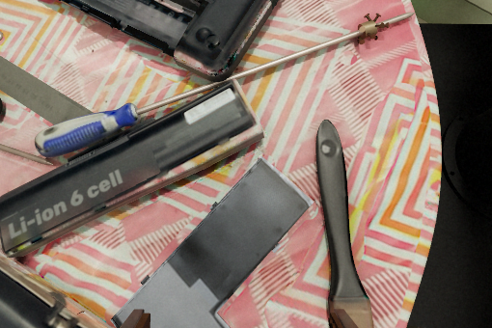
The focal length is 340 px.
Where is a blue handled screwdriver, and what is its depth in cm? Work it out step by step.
Position in the image: (129, 115)
Edge pixels: (35, 148), (413, 14)
Size in pixels = sqrt((413 - 35)**2 + (148 - 14)**2) = 401 px
Actual size ~ 31.3 cm
Depth = focal length * actual size / size in pixels = 340 * 31.3 / 401 = 26.5 cm
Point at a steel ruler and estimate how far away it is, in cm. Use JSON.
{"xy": [48, 100], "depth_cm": 29.3}
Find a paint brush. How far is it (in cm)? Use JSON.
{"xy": [343, 279], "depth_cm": 21.7}
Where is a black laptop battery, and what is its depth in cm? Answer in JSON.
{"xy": [51, 204], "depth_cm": 24.3}
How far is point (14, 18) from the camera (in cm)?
32.8
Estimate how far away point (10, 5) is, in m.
0.333
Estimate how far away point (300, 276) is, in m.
0.230
